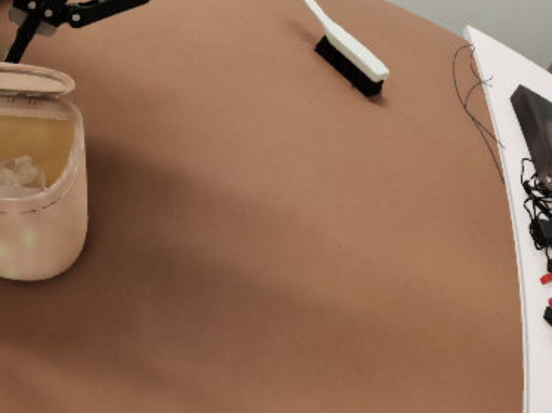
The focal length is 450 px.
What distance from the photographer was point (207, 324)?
0.406 m

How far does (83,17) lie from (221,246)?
0.900ft

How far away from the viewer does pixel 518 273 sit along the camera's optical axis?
0.585 meters

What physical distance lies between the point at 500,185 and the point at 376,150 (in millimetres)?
246

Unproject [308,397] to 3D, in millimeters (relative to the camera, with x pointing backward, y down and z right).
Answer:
(-392, 178, 34)

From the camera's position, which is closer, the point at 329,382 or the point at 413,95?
the point at 329,382

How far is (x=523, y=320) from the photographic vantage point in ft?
1.755

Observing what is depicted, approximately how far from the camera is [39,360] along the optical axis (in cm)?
33.3

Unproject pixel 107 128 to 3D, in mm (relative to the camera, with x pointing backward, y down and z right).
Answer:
(-514, -98, -205)

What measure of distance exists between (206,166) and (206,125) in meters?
0.072

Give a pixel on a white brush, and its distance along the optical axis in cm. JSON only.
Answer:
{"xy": [370, 68], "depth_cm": 68.0}

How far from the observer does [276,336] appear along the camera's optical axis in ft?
1.379

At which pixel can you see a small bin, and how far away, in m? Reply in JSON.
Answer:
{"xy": [17, 249], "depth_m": 0.322}

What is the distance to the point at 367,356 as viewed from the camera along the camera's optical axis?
437 millimetres

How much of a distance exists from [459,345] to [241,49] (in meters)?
0.541

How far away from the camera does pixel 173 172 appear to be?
0.503 metres

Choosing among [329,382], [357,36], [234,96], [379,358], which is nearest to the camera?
[329,382]

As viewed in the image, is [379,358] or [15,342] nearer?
[15,342]

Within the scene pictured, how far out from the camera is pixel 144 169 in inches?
19.40
